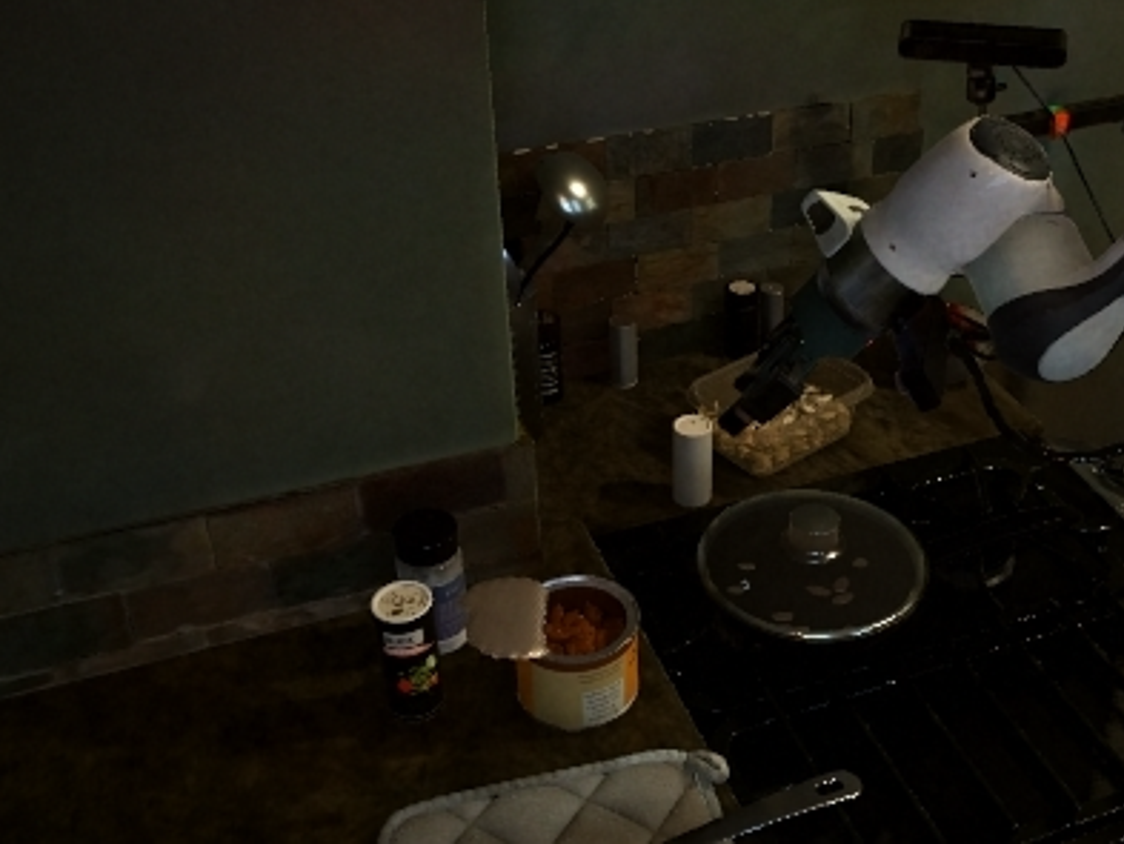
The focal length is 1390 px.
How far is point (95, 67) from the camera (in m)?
0.779
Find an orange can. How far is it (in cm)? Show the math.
Pixel: (587, 702)
Edge pixels: (480, 652), (637, 652)
Apparent span = 637 − 480 = 157 px
Real span ≈ 10.5 cm
Distance from the camera = focal length × real span ÷ apparent span = 1390 × 10.5 ÷ 157 = 93.0 cm
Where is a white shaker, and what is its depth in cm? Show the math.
Pixel: (690, 456)
Edge pixels: (692, 414), (692, 505)
Apparent span = 505 − 414 = 91 px
Real span ≈ 9.5 cm
Distance from the camera = focal length × real span ÷ apparent span = 1390 × 9.5 ÷ 91 = 145.1 cm
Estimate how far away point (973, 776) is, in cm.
105.6
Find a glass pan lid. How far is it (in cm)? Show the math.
Pixel: (773, 582)
Edge pixels: (697, 563), (925, 563)
Apparent span = 925 − 697 = 228 px
Real span ≈ 19.6 cm
Distance from the camera = focal length × real span ÷ apparent span = 1390 × 19.6 ÷ 228 = 119.5 cm
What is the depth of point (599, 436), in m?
1.527
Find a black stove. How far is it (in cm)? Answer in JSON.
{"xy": [1088, 816], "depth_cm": 105.5}
